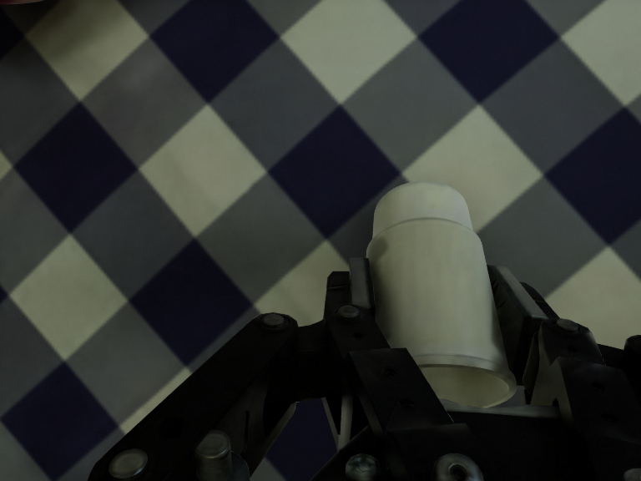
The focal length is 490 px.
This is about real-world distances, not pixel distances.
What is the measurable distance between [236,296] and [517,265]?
12.5 cm

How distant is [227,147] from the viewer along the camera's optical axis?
0.221 m

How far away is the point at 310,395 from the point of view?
0.118 metres

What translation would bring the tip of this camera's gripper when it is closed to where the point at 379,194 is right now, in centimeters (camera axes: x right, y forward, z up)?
(-0.9, 4.8, 3.5)

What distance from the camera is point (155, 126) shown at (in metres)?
0.223

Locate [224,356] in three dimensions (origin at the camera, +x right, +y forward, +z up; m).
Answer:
(-0.020, 0.102, -0.024)

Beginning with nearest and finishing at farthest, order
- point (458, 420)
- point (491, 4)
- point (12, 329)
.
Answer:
1. point (458, 420)
2. point (491, 4)
3. point (12, 329)

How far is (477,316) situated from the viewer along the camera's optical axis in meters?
0.135

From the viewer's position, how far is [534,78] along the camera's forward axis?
20.8cm

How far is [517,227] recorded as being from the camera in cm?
21.1

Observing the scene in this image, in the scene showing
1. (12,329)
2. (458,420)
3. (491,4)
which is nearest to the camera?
(458,420)

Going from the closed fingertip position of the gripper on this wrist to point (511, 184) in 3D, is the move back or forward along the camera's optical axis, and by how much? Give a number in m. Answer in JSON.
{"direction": "forward", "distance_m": 0.043}

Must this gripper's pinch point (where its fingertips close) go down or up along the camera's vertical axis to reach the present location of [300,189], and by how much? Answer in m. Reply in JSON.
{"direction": "up", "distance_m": 0.037}

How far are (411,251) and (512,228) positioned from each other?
86 millimetres

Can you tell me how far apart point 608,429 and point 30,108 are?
25.2 cm

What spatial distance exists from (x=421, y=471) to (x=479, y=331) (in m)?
0.070

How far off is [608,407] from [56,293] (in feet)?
0.742

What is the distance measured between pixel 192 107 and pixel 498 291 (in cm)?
15.3

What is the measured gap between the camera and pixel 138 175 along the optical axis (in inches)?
8.84

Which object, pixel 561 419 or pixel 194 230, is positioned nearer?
pixel 561 419

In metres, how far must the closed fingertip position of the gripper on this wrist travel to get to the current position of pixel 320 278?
0.062

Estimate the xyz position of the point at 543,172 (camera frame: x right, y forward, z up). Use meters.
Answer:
(0.095, 0.209, 0.029)

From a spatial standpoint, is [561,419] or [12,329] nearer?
[561,419]

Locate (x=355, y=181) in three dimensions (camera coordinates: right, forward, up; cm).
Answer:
(1.6, 21.6, 2.6)

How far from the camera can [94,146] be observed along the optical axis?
22.6 cm

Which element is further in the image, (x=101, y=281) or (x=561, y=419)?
(x=101, y=281)

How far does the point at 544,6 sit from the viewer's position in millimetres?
207
